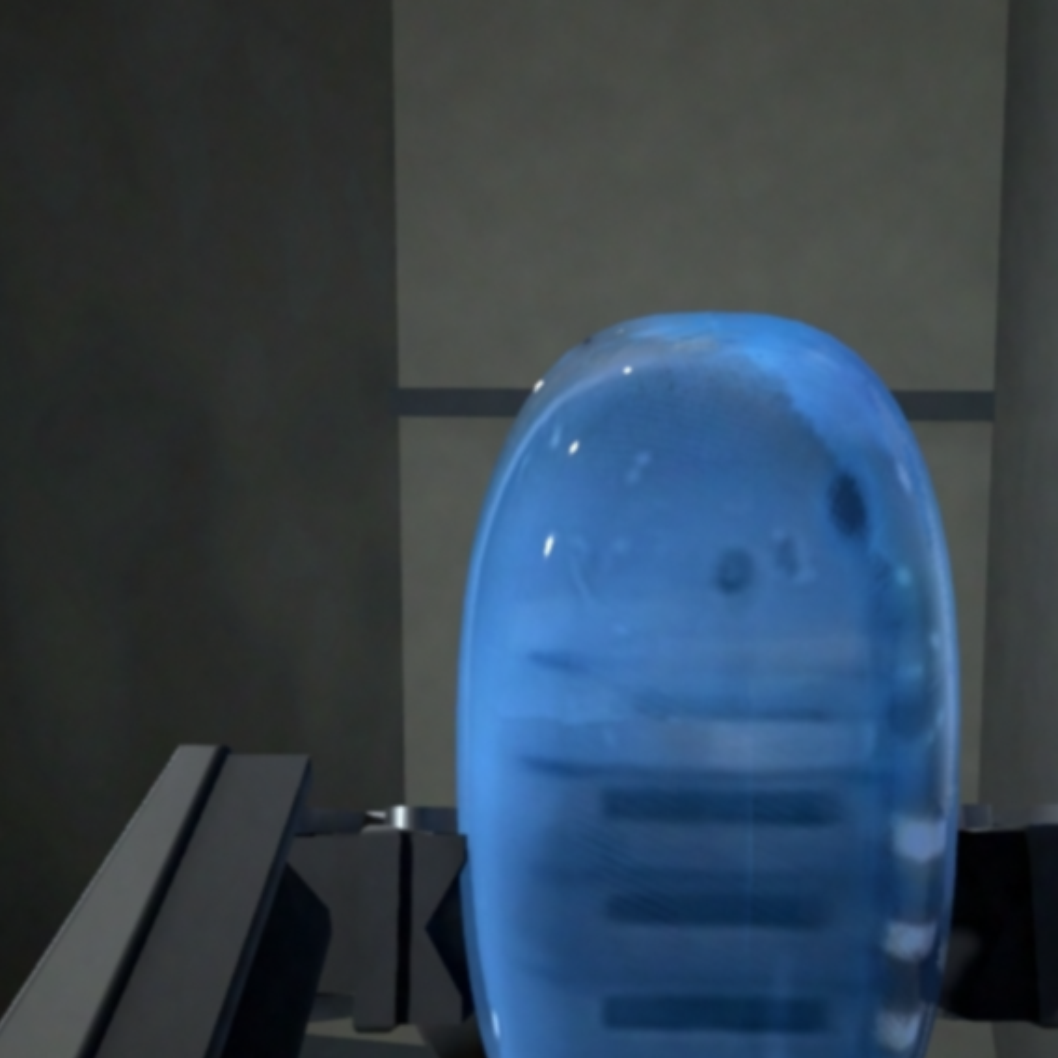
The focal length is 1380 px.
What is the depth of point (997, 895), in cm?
16.2
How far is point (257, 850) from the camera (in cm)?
11.6
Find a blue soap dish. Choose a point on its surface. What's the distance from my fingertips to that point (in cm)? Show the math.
Where the fingertips would meet: pixel (724, 756), depth ≈ 14.6 cm
Blue soap dish: pixel (770, 1016), depth ≈ 15.2 cm
Ahead = object depth − fingertip depth = 15.2 − 14.6 = 0.6 cm
Right of the fingertips ≈ 0.5 cm
Down from the fingertips ≈ 2.9 cm
Straight-line distance = √(ahead² + right² + down²) = √(0.6² + 0.5² + 2.9²) = 3.0 cm
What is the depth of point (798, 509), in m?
0.144
